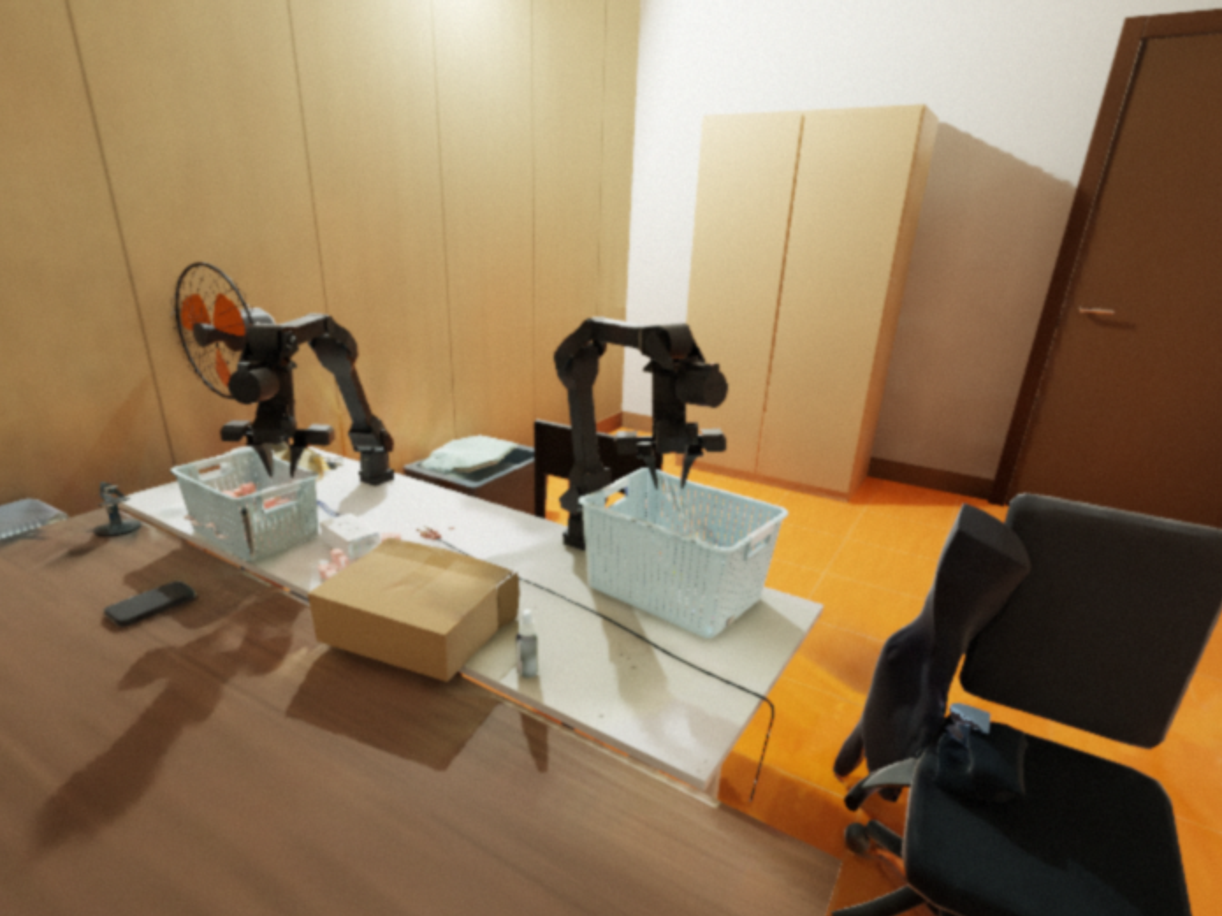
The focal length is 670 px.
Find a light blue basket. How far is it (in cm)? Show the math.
Position in the image: (609, 533)
Edge pixels: (583, 524), (766, 579)
Size in pixels = sqrt((766 - 583)^2 + (579 - 524)^2) = 191 px
True size ≈ 33.4 cm
Depth = focal length * true size / size in pixels = 670 * 33.4 / 191 = 117.2 cm
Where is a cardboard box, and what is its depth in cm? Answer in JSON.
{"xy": [431, 628], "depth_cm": 95.9}
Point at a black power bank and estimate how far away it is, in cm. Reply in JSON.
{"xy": [183, 593], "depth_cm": 120.2}
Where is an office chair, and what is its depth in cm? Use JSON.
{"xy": [1041, 832], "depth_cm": 115.3}
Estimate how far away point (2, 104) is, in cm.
160.4
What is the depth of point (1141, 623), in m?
1.242
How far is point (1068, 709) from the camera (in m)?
1.352
